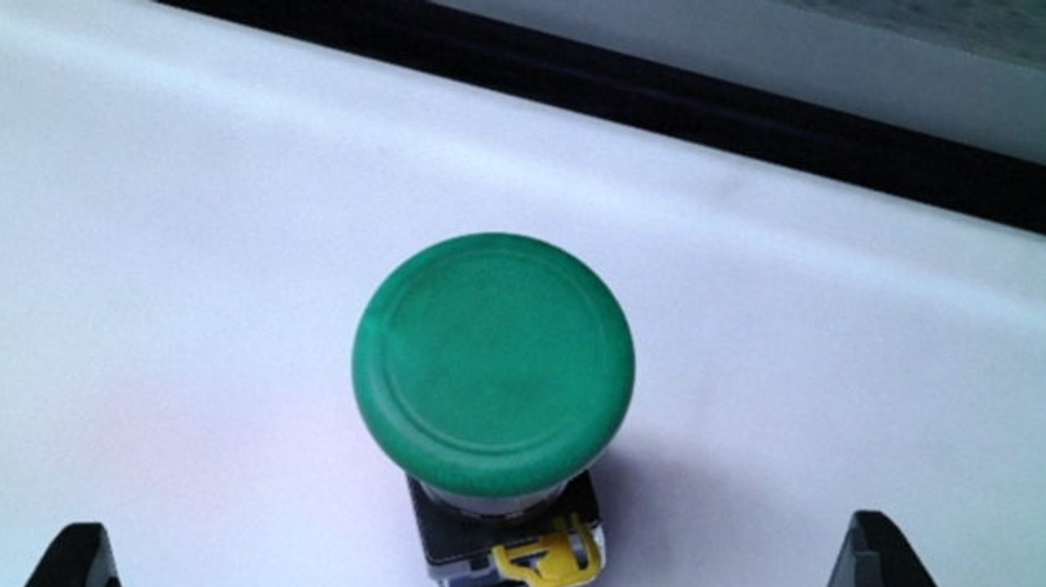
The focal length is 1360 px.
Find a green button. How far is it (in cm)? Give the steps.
Pixel: (461, 337)
Opposite edges: (373, 439), (633, 390)
Size in pixels = sqrt((633 - 373)^2 + (439 - 390)^2) = 265 px
Actual size: about 3.4 cm
Depth = focal length * actual size / size in pixels = 1360 * 3.4 / 265 = 17.4 cm
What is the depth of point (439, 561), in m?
0.211
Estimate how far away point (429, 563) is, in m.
0.211
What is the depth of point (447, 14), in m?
0.311
